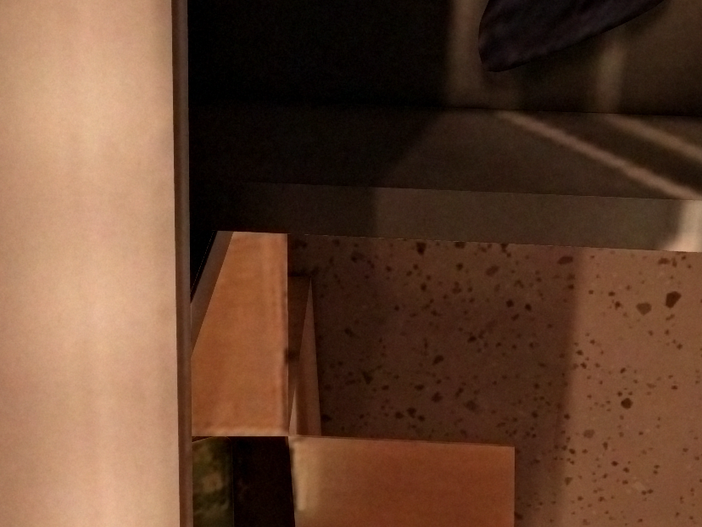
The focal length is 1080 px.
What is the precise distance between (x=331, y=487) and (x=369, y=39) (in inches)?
20.54

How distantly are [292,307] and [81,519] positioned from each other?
0.848 metres

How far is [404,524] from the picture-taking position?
0.868m

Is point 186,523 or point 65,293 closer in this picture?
point 65,293

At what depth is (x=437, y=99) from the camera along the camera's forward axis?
0.408 meters

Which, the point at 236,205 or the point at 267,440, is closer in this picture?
the point at 236,205

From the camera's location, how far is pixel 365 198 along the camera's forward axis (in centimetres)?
32.0

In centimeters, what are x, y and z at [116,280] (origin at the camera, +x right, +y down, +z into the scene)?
(-4.1, 0.3, 18.6)

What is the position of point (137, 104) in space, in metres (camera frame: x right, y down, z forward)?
(-0.035, -0.026, 0.174)

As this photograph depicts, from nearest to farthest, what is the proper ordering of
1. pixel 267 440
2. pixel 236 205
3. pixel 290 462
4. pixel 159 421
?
pixel 159 421 → pixel 236 205 → pixel 290 462 → pixel 267 440

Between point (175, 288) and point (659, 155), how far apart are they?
22.1 cm

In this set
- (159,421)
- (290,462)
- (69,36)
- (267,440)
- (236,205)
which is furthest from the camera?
(267,440)

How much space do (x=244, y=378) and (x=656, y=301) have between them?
1.612 feet

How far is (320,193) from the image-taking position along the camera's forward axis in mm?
320

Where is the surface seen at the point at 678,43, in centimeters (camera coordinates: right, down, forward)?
(11.8, -8.0, 39.9)

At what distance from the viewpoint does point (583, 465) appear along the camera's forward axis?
1205 millimetres

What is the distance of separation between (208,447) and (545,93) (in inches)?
32.40

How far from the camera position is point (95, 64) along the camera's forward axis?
6.77 inches

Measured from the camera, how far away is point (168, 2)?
16.8 cm

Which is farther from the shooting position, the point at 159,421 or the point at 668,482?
the point at 668,482

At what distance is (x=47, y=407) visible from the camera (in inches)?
7.73

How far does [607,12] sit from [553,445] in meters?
0.868

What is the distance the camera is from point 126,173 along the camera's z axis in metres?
0.179
